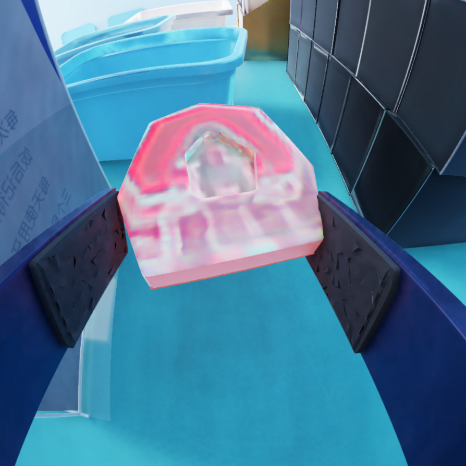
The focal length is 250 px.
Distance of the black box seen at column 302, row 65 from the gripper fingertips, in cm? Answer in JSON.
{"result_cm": 34.7}

